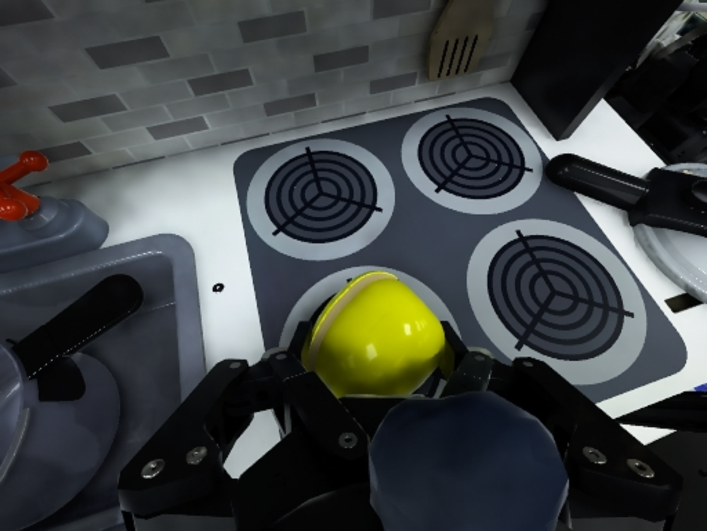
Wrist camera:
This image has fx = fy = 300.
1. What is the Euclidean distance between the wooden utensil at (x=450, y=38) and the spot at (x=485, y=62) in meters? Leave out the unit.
0.064
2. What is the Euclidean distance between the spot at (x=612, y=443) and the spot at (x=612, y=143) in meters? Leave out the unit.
0.282
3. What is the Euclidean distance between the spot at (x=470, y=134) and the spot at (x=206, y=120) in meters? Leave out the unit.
0.223
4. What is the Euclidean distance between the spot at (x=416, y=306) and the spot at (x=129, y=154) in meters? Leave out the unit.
0.260
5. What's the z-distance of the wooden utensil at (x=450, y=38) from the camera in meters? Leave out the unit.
0.222
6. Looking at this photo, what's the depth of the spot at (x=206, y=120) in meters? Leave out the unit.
0.237
